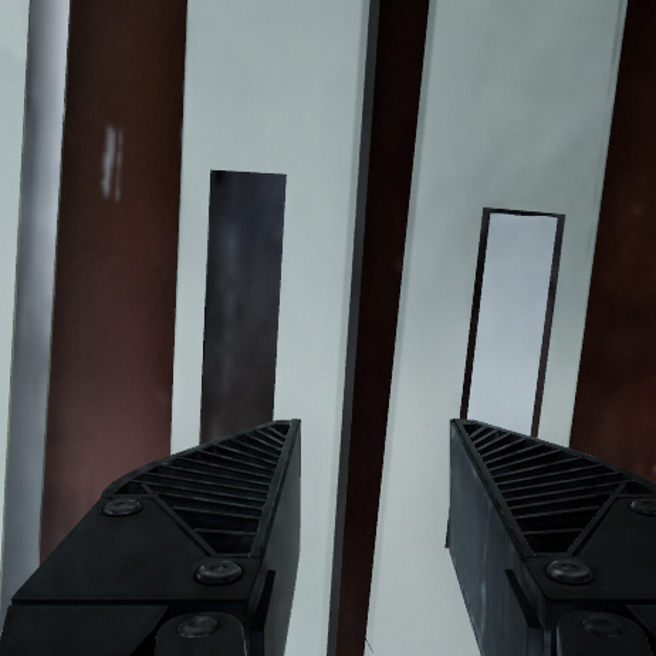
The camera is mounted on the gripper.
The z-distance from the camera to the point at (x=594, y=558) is 8.6 centimeters.
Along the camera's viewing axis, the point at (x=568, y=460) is 12.0 centimeters out.
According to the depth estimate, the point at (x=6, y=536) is 21.6 centimeters from the camera.
